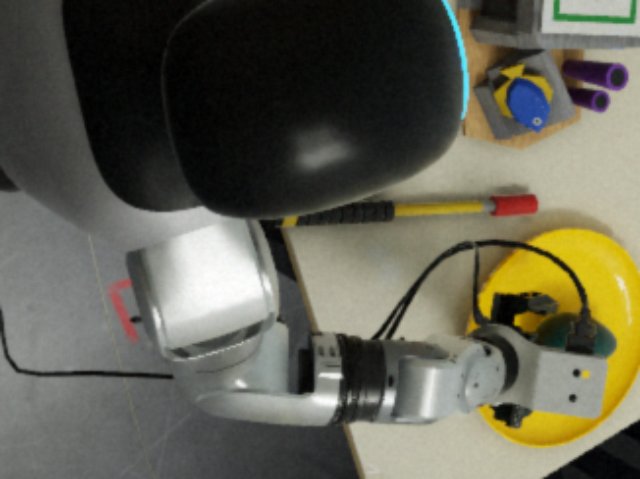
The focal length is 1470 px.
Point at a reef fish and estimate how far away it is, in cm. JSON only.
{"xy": [533, 95], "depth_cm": 126.0}
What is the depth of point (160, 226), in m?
0.802
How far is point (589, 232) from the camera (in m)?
1.338
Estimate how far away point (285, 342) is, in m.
1.032
